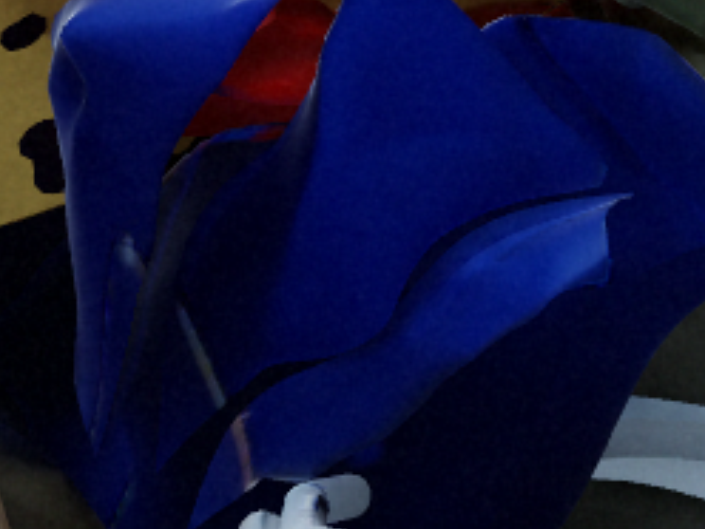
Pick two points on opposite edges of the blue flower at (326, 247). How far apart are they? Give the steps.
True size ≈ 29.2 cm
Edge pixels: (51, 26), (596, 464)
Apparent size = √((596 - 51)² + (464 - 26)²) = 699 px
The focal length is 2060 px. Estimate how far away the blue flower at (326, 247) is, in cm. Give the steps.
Depth = focal length · true size / apparent size = 2060 · 29.2 / 699 = 86.1 cm
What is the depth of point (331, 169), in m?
0.831
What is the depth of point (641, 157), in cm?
86.2
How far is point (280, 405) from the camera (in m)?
0.857
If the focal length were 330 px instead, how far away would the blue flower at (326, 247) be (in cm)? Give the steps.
Depth = focal length · true size / apparent size = 330 · 29.2 / 699 = 13.8 cm
